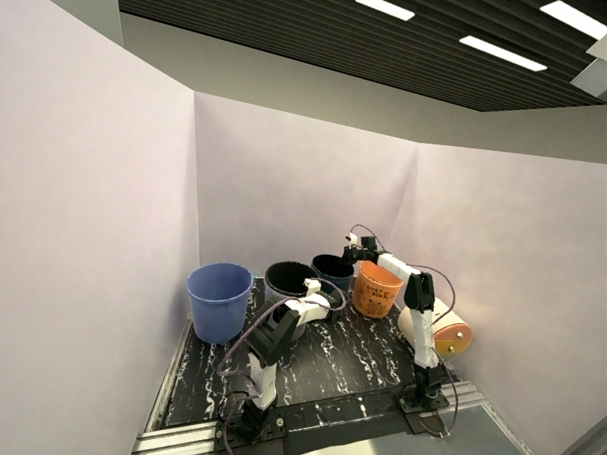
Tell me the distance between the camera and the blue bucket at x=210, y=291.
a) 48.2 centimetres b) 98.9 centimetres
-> b
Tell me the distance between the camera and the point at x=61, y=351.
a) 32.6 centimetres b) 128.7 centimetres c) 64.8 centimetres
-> a
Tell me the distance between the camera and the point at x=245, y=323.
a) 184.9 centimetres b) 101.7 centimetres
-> b
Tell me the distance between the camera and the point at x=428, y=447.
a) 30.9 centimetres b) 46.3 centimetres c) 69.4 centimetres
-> c
